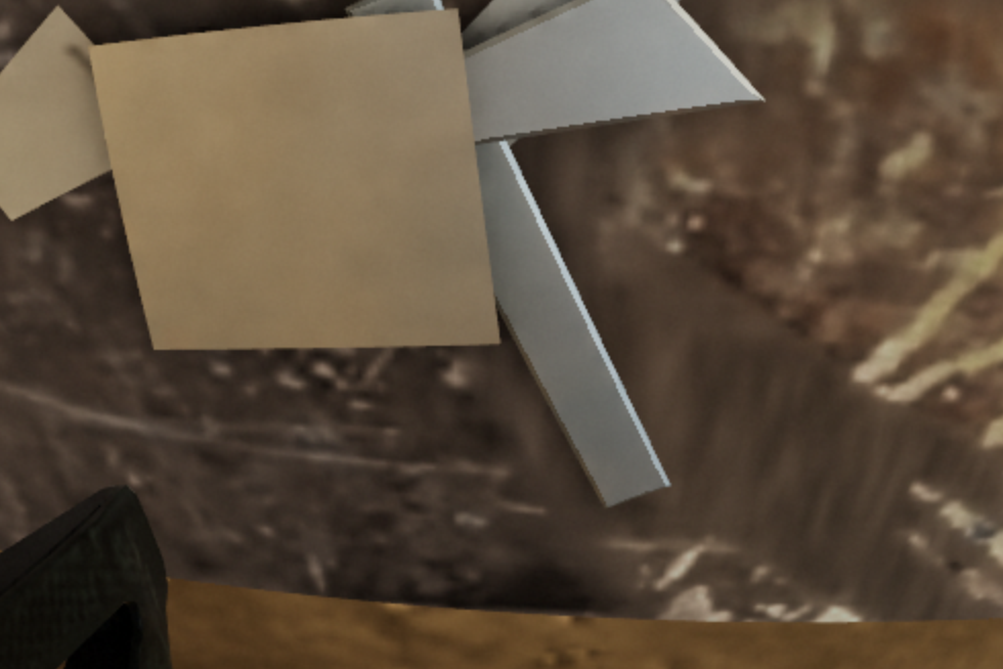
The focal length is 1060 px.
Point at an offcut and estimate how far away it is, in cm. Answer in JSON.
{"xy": [572, 48], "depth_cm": 19.1}
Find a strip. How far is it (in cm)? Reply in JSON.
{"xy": [522, 277], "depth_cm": 21.6}
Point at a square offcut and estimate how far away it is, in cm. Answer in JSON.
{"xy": [355, 115], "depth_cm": 19.5}
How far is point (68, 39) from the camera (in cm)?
19.3
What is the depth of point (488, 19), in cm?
19.2
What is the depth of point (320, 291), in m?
0.216
